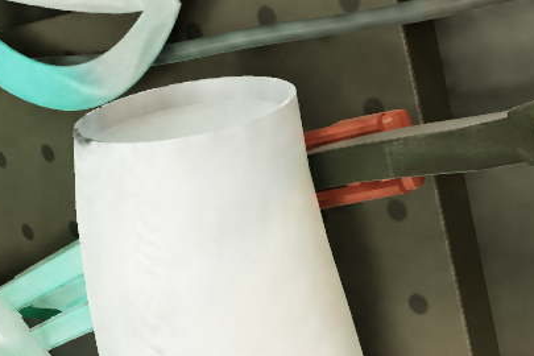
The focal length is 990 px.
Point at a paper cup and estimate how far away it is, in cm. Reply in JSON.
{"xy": [199, 281], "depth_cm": 20.8}
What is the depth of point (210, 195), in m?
0.203
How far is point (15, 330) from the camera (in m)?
0.310
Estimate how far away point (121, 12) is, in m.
0.259
